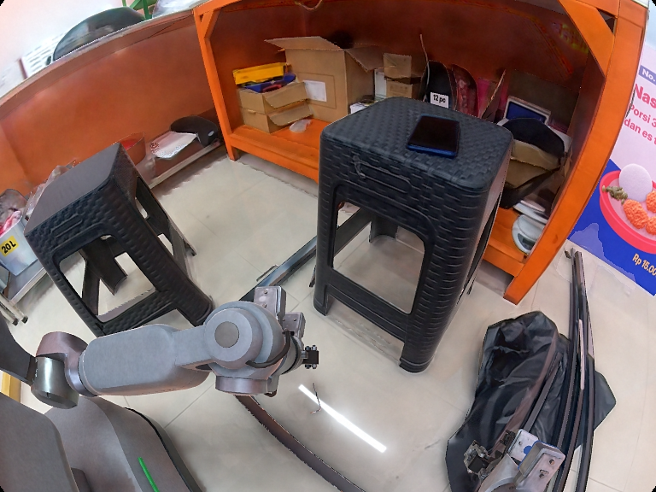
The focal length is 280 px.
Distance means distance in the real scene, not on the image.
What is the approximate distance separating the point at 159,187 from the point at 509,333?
5.436ft

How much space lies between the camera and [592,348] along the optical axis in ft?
1.785

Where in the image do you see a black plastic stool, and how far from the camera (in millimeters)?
(379, 131), 417 millimeters

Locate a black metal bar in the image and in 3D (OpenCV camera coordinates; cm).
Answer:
(566, 395), at (64.2, 40.3, 48.0)

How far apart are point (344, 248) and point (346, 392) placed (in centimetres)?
46.6

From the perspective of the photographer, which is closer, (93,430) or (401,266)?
(93,430)

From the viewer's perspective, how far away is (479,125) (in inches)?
17.11

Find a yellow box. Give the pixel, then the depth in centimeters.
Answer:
[274, 73], 118.3 centimeters

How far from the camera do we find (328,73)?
110.5cm

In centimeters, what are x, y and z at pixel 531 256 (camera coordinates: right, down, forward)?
(53.0, 2.8, 59.5)

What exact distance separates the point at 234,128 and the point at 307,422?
1381mm

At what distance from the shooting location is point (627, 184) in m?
0.617

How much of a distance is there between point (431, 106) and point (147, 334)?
0.618 m

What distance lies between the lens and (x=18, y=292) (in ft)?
2.292

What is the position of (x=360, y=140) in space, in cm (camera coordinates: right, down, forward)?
(4.8, -15.7, 39.5)

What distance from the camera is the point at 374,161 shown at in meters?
0.382

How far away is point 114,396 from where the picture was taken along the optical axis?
578 mm

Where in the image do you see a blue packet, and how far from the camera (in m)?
[259,87], 1.180 m

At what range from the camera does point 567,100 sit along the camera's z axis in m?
0.700

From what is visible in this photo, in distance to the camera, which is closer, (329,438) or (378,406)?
(329,438)

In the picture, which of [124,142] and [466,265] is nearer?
[466,265]
